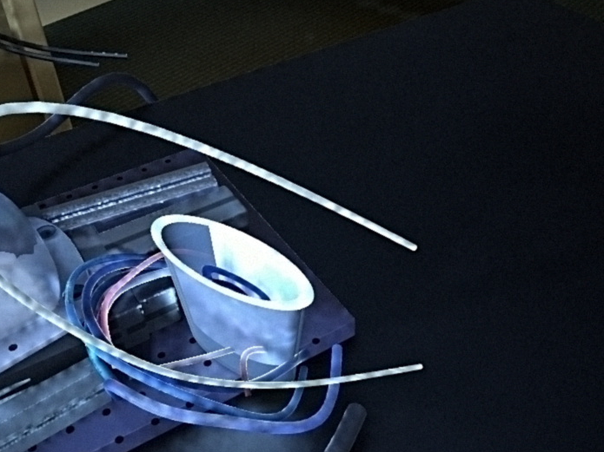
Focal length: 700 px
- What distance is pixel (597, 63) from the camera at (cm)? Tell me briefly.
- I'd estimate 85.5 cm.
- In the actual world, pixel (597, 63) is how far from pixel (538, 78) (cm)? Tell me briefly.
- The distance is about 8.4 cm.
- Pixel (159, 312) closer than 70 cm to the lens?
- yes
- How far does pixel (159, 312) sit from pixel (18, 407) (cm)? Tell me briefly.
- approx 11.9 cm
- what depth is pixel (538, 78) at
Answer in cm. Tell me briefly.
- Looks like 83.4 cm.
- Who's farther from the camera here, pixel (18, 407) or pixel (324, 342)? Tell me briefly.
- Pixel (324, 342), it's more distant.
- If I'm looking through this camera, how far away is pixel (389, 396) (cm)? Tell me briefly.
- About 50.1 cm.
